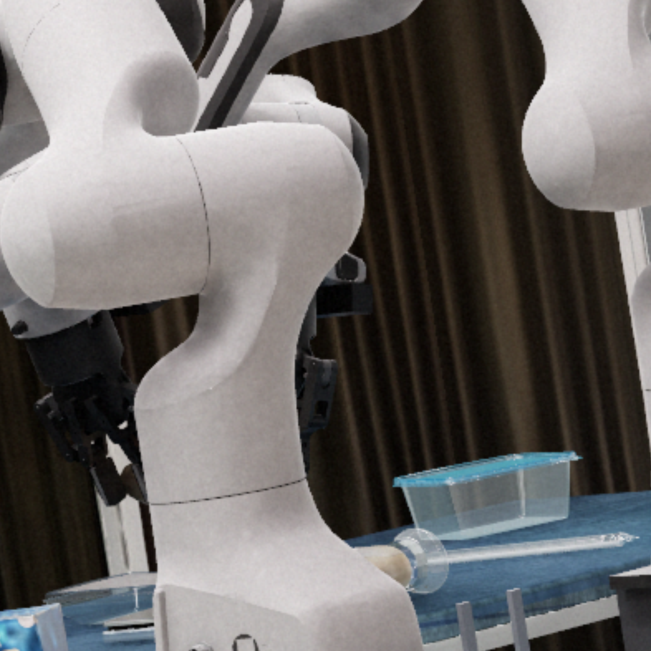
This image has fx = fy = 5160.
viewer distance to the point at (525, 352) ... 4.85 m.
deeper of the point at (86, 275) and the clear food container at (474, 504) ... The clear food container at (474, 504).
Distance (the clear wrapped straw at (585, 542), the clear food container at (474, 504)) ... 0.28 m.
